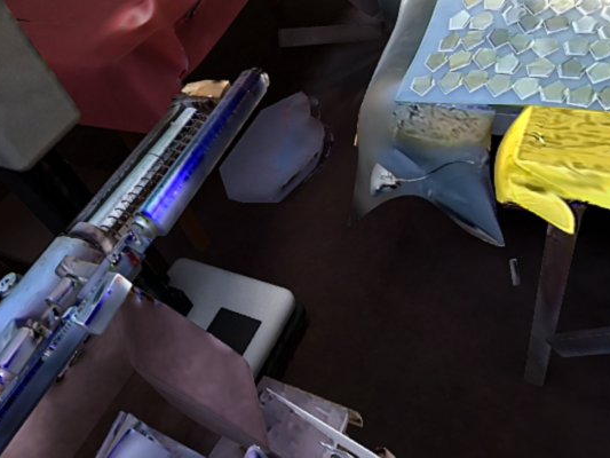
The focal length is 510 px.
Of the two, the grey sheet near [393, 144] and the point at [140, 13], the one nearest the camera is the grey sheet near [393, 144].
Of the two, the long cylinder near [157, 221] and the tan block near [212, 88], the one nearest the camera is the long cylinder.
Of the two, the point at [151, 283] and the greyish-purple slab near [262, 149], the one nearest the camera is the point at [151, 283].
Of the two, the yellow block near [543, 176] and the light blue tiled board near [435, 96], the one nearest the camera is the yellow block.
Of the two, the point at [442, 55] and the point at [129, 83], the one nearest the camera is the point at [442, 55].
